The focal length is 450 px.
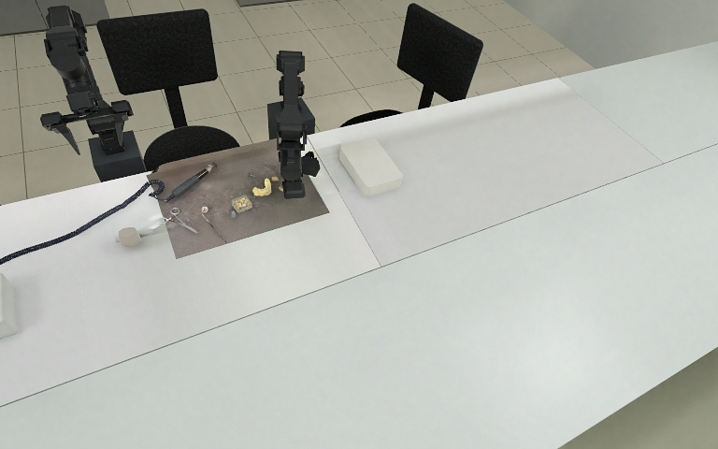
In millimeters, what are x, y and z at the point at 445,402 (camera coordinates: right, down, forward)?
(206, 424, 1070)

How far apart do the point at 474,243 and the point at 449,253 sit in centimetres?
9.7

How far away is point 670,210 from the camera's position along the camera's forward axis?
62.52 inches

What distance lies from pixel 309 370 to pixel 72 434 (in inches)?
20.07

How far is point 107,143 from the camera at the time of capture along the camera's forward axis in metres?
1.42

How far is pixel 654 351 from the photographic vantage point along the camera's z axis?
122.0cm

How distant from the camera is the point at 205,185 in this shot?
1420mm

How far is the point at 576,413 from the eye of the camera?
3.567 ft

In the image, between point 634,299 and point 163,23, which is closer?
point 634,299

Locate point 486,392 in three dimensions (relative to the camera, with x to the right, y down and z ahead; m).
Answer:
(0.311, 0.409, 1.097)

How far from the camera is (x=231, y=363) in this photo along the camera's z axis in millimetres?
1073

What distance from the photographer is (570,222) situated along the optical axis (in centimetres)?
149.6

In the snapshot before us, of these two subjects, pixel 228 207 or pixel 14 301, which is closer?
pixel 14 301

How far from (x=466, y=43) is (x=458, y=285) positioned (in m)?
1.05

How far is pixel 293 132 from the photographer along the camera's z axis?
47.51 inches

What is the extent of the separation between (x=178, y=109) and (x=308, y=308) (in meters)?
1.29

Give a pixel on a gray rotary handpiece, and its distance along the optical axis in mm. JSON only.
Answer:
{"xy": [190, 184], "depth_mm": 1386}

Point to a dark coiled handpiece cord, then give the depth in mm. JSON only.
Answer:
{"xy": [84, 228], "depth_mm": 1255}

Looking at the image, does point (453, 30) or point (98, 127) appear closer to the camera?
point (98, 127)
